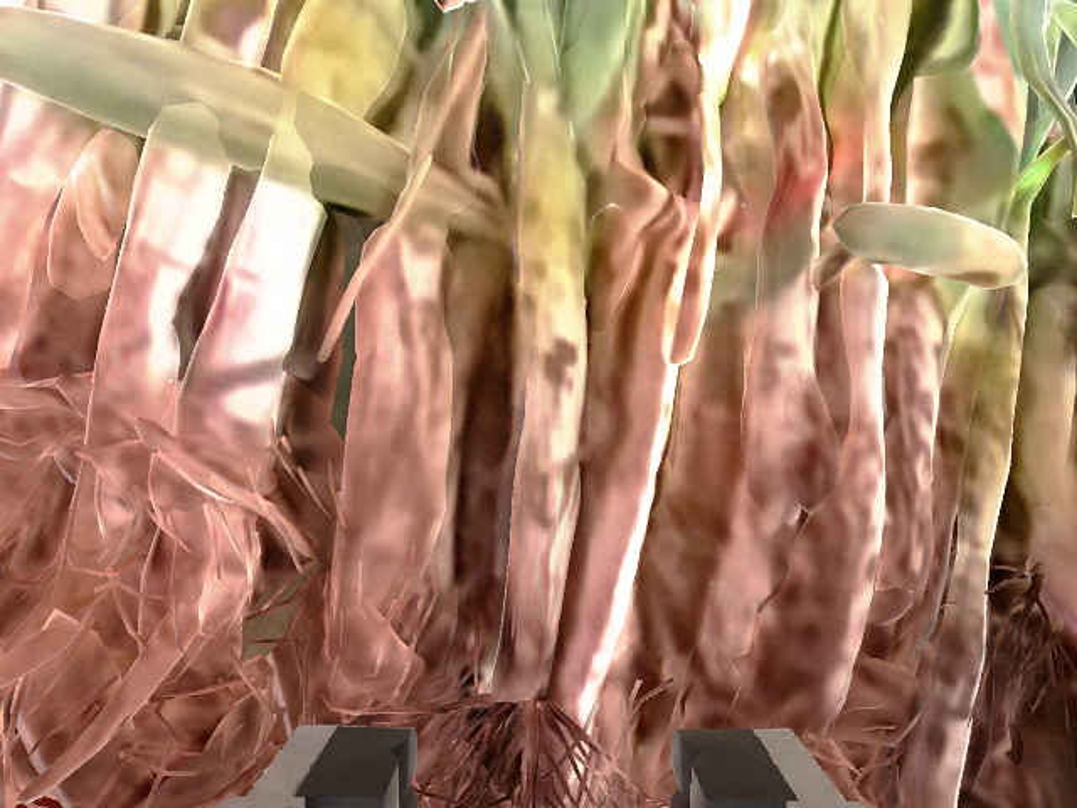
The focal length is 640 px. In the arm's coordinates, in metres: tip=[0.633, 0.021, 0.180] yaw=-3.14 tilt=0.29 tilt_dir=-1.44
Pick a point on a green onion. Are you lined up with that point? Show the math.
Green onion: pixel (546, 561)
Spot straight below the gripper: (557, 666)
Gap right in the picture: about -0.003 m
Gap up in the picture: about 0.031 m
Picture right, in the arm's axes = (cos(yaw), sin(yaw)) = (cos(-3.14), sin(-3.14)) = (-1.000, -0.002)
Picture up, in the arm's axes = (-sin(yaw), cos(yaw)) = (0.002, -1.000)
Move = gap right * picture right + gap up * picture up = -0.003 * (-1.000, -0.002) + 0.031 * (0.002, -1.000) = (0.003, -0.031) m
Goal = tip + move = (0.633, 0.021) + (0.003, -0.031) = (0.636, -0.010) m
Distance to move = sqrt(0.003^2 + (-0.031)^2) = 0.031 m
Lined up (within 0.02 m)? 0.031 >= 0.02, so no
